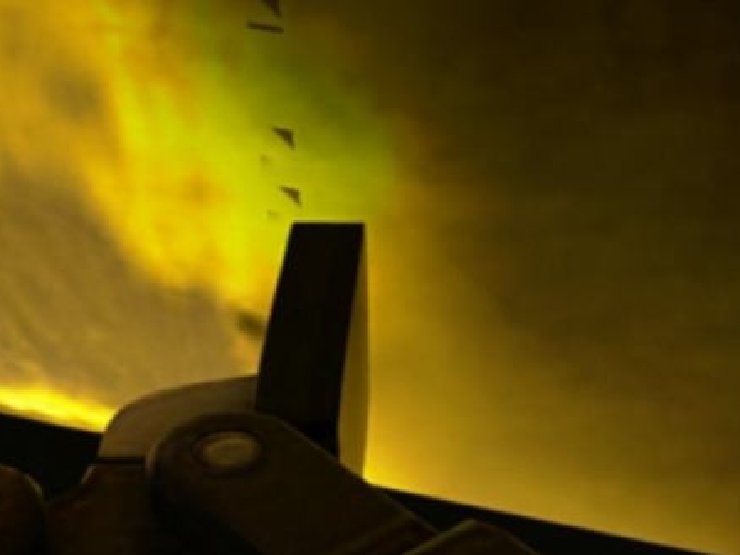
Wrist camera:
**Question:** Is the point at (x=370, y=175) nearer the camera than the point at (x=96, y=347) is?
**Answer:** Yep.

**Question:** What's the distance to the point at (x=231, y=337) from the camera position?
**Answer:** 237 millimeters.

**Question:** Checking: how far is the point at (x=31, y=318) from my camera right now?
**Answer:** 249 millimeters.

